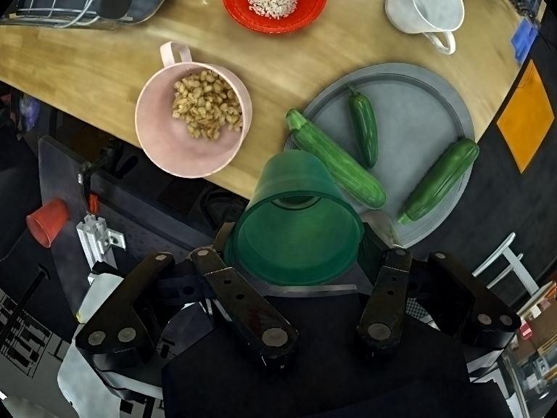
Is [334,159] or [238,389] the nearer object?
[238,389]

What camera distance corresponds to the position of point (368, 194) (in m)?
0.306

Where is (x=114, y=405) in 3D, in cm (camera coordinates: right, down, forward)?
(-24.2, 29.1, 19.4)

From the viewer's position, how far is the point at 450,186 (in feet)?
0.939

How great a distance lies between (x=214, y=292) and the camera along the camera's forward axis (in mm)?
65

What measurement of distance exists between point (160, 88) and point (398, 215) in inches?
16.05

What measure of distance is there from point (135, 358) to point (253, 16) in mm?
313

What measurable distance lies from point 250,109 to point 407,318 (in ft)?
0.830

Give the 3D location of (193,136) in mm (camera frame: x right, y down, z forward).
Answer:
(-117, -99, 296)

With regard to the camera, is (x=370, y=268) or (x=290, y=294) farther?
(x=370, y=268)

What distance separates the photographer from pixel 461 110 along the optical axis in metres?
0.253

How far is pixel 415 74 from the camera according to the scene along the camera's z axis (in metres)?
0.237

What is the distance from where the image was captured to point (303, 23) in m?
0.186

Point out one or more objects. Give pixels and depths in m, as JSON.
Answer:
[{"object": "pink bowl", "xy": [160, 137], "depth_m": 0.258}, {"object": "green vegetable", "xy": [360, 115], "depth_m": 0.256}, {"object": "long cucumber", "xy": [362, 193], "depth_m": 0.307}, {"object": "dark green cup", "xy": [275, 250], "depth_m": 0.168}]

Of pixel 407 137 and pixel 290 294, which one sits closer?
pixel 290 294

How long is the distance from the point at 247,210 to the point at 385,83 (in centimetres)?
27.0

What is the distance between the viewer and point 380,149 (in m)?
0.309

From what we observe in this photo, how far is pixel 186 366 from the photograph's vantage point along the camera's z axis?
0.145ft
